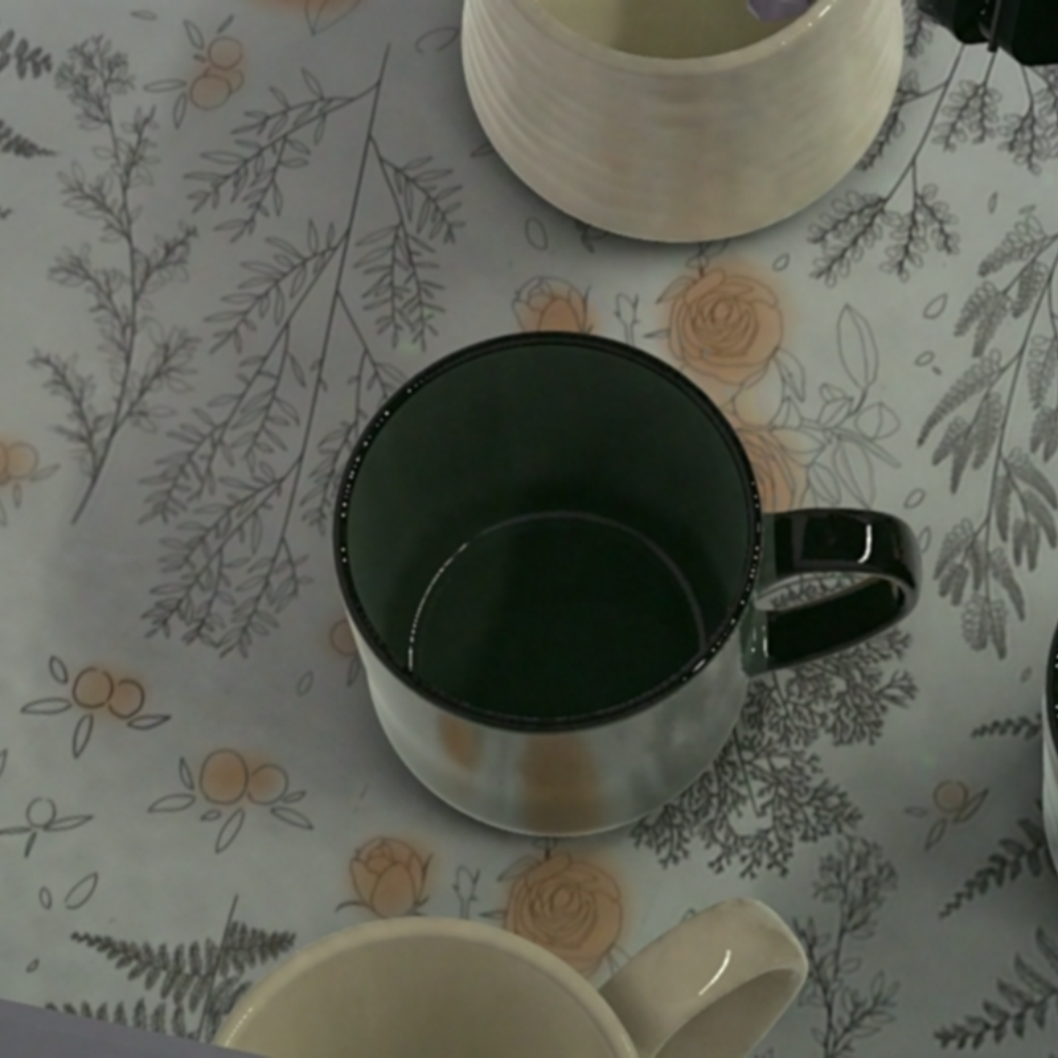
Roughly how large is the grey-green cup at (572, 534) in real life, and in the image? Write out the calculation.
Physical size ≈ 10.8 cm
Edges: (437, 359), (728, 736)
Size in the image = √((728 − 437)² + (736 − 359)²) = 476 px
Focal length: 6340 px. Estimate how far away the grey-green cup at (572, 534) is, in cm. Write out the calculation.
Depth = focal length × physical size ÷ size in the image = 6340 × 10.8 ÷ 476 = 143.8 cm
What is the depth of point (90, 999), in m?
1.404
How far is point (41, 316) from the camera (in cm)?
146.4
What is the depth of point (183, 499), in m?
1.446
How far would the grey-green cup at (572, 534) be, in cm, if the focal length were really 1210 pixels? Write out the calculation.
Depth = focal length × physical size ÷ size in the image = 1210 × 10.8 ÷ 476 = 27.5 cm
